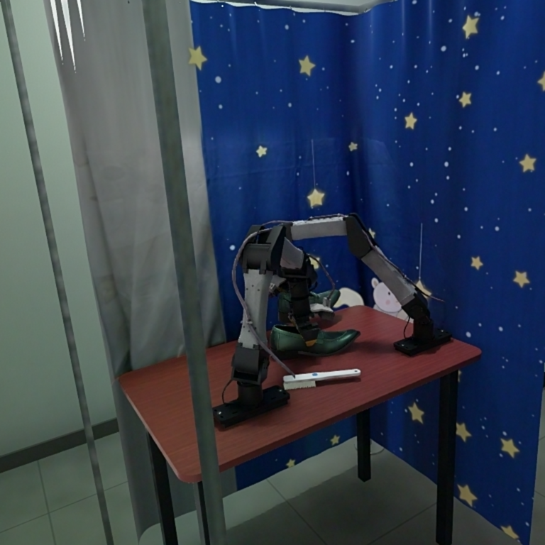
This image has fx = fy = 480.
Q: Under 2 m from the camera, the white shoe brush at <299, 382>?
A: yes
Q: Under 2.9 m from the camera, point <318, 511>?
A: yes
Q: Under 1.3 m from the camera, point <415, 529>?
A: no
